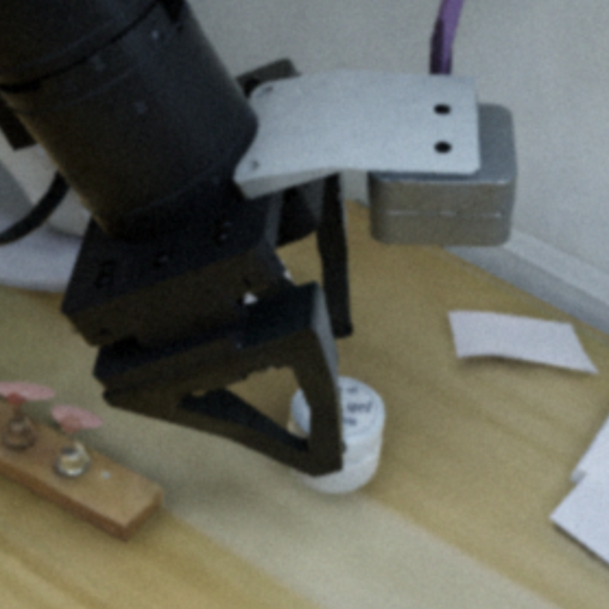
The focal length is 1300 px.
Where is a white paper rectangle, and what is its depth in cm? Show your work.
Location: (470, 335)
Edge pixels: (454, 332), (582, 347)
Size in pixels = sqrt((582 - 454)^2 + (347 - 332)^2) = 129 px
Physical size: about 5.5 cm
Depth = focal length * physical size / size in pixels = 1300 * 5.5 / 129 = 55.4 cm
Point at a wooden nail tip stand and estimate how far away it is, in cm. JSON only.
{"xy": [116, 503], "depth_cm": 44.0}
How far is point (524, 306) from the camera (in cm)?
56.4
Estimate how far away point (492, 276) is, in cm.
57.6
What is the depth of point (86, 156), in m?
0.353
